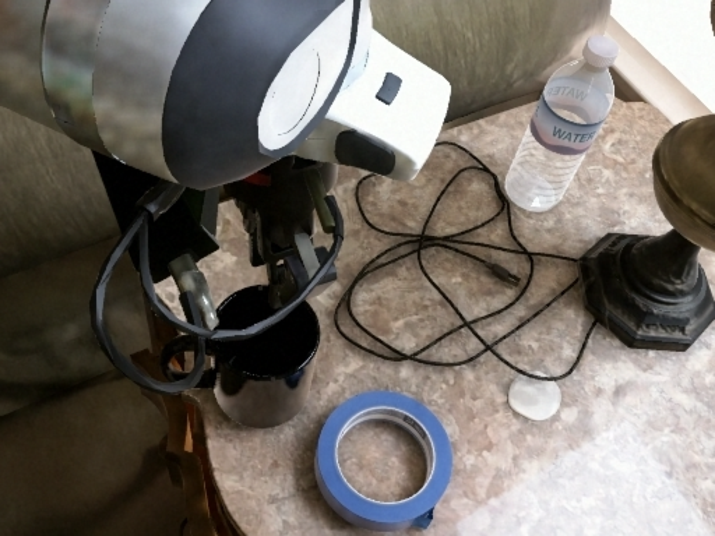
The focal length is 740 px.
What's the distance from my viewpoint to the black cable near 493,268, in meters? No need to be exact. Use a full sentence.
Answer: The camera sees the black cable near 493,268 at a depth of 0.72 m.
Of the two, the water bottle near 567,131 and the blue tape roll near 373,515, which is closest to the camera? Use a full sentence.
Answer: Of the water bottle near 567,131 and the blue tape roll near 373,515, the shallower in depth is the blue tape roll.
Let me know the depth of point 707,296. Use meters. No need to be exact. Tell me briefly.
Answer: The camera is separated from point 707,296 by 0.71 m.
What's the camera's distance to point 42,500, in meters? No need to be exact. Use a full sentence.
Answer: From where the picture was taken, point 42,500 is about 1.08 m away.
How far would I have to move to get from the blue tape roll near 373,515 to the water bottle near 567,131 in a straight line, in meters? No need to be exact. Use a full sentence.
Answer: Measured in 3D, the distance from the blue tape roll near 373,515 to the water bottle near 567,131 is 0.38 m.
